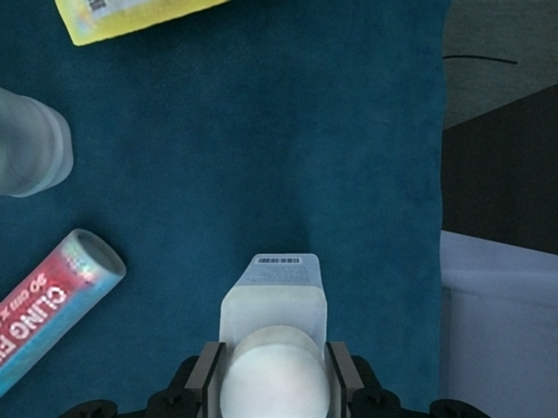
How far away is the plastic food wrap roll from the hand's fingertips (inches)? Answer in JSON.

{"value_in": 7}

